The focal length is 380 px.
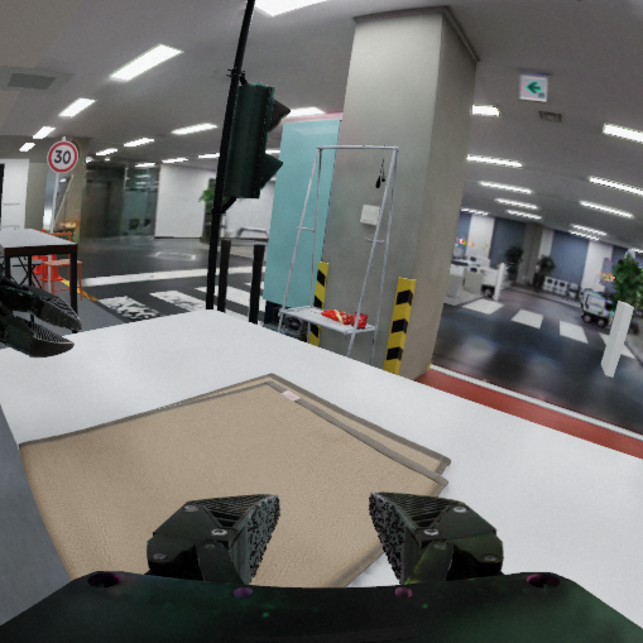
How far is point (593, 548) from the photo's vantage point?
0.273 metres

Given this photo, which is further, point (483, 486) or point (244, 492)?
point (483, 486)

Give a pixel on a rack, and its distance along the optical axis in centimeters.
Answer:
(354, 331), 210.1 centimeters

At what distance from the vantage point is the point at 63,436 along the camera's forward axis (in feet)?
1.169

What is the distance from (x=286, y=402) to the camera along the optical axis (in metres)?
0.534

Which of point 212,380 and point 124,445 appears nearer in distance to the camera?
point 124,445

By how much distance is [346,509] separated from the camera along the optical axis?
1.093 feet

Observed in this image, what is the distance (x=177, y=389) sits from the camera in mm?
529

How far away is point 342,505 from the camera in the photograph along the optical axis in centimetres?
33.8

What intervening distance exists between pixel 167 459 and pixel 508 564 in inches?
14.38

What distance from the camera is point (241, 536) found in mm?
104

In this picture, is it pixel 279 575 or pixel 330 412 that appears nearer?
pixel 279 575

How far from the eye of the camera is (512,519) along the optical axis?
1.081ft

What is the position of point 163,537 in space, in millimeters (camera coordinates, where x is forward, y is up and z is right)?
(89, -62, -46)

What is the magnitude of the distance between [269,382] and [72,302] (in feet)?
4.271

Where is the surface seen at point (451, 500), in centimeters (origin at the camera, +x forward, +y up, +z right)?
(13.0, -7.0, 5.1)

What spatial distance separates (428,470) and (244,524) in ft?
1.146

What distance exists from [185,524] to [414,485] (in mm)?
332
